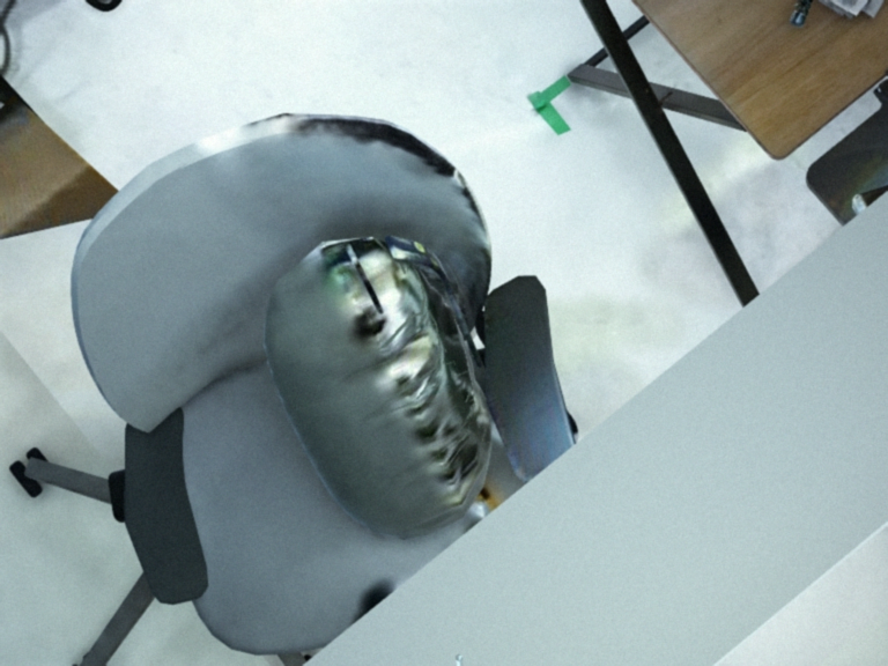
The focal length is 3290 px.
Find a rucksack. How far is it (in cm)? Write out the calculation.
Location: (400, 350)
Edge pixels: (291, 423), (476, 348)
Size in the image = sqrt((476 - 291)^2 + (423 - 348)^2) = 200 px
Real size: about 27.3 cm
Distance = focal length * real size / size in the image = 3290 * 27.3 / 200 = 449.1 cm
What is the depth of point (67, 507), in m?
4.994
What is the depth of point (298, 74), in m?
5.130
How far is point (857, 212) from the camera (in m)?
4.026
